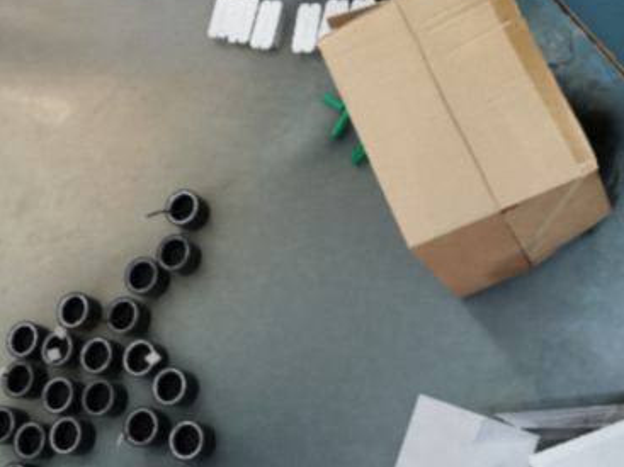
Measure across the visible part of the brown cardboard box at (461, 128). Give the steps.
Actual span: about 23.1 cm
Edges: (374, 168), (559, 85)
Span in pixels = sqrt((559 - 374)^2 + (168 - 85)^2) = 203 px
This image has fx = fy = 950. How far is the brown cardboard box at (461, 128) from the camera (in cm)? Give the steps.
Depth = focal length * actual span / span in pixels = 950 * 23.1 / 203 = 108.1 cm
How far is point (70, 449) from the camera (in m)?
1.41
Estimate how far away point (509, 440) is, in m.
1.24
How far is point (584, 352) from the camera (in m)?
1.24
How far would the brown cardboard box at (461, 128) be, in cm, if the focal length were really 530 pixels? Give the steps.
Depth = focal length * actual span / span in pixels = 530 * 23.1 / 203 = 60.3 cm
